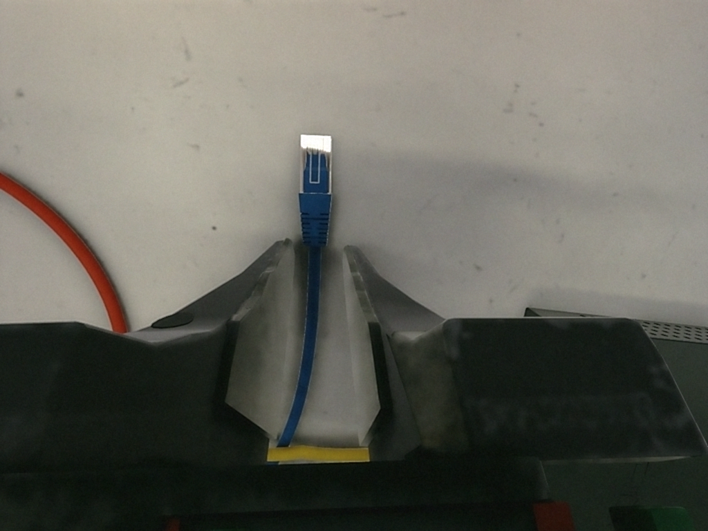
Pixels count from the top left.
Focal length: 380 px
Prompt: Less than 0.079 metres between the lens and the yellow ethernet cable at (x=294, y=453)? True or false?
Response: false

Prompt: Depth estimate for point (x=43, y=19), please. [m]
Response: 0.141 metres

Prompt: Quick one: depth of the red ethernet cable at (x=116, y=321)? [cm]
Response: 16.1 centimetres

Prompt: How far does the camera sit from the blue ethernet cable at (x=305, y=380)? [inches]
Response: 6.6 inches

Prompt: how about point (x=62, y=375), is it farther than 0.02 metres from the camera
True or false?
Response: true

